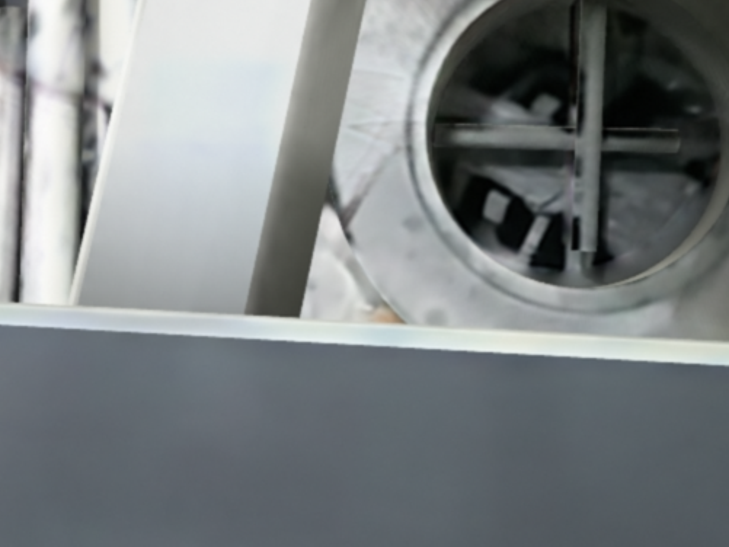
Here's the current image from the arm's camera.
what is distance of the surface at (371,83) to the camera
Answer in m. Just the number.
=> 0.817
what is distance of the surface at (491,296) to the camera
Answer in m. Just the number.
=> 0.800
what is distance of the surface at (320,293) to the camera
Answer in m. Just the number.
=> 0.963
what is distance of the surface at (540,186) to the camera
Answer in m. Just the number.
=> 0.871
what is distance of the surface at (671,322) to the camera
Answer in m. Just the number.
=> 0.784
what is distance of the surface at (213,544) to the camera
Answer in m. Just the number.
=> 0.106
